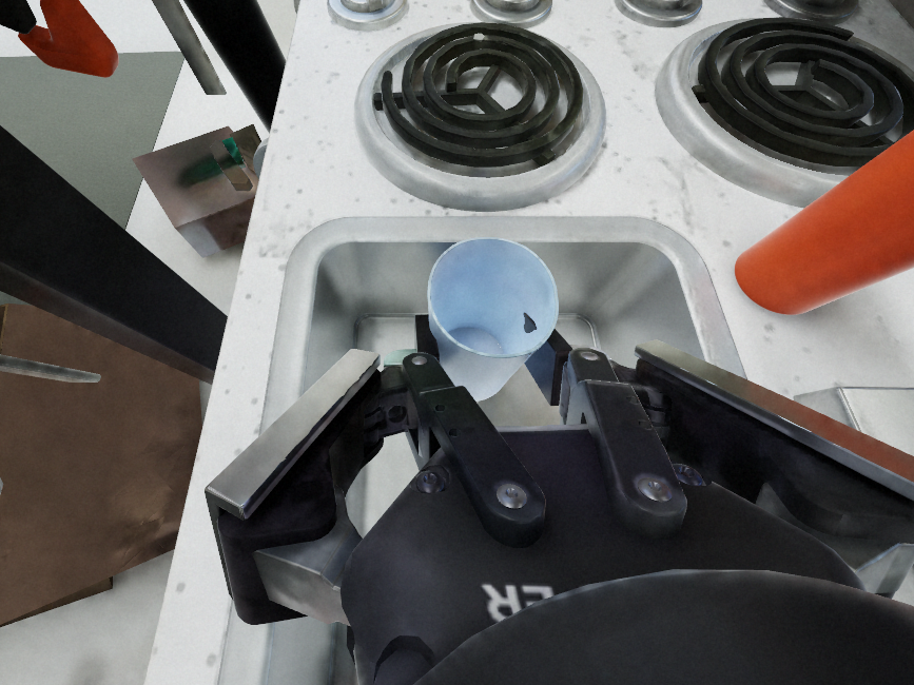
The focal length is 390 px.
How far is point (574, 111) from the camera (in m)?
0.191
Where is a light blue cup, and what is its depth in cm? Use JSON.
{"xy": [486, 276], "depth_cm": 16.5}
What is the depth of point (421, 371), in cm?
11.5
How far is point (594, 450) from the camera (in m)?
0.086
